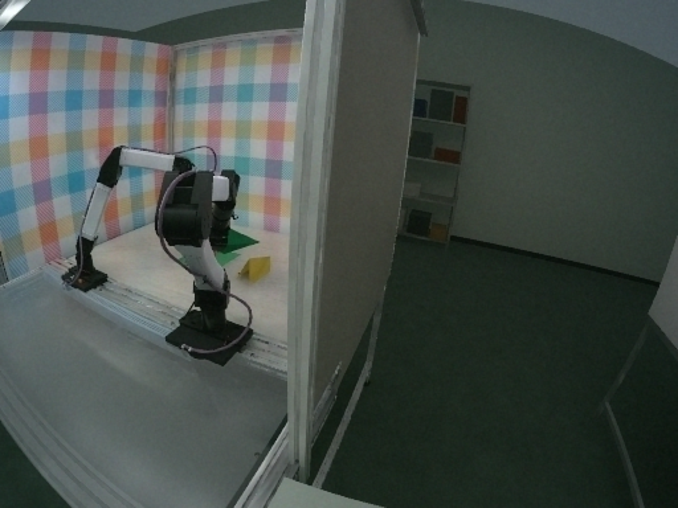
Estimate the true distance between the point at (x=200, y=271) and the point at (x=309, y=324). In millimeters, please.

~380 millimetres.

Give the depth of the yellow paper plane at (x=264, y=269) relative to the camera. In millimeters, please.

~1170 millimetres.

Based on this photo, what's the distance between the yellow paper plane at (x=264, y=269) and the point at (x=408, y=304)? In millimeters, please.

~1614 millimetres.

Judging from the image, how far is the point at (x=65, y=265) from the point at (x=407, y=467)? In millimeters, please.

~1644 millimetres.

I'd like the distance from the camera to the point at (x=200, y=271). In millimeters, please.

~650 millimetres.

Work out whether the point at (x=309, y=324) or the point at (x=408, y=304) is the more distant one.

The point at (x=408, y=304).

Which is further off, the point at (x=65, y=265) or the point at (x=121, y=196)?

The point at (x=121, y=196).

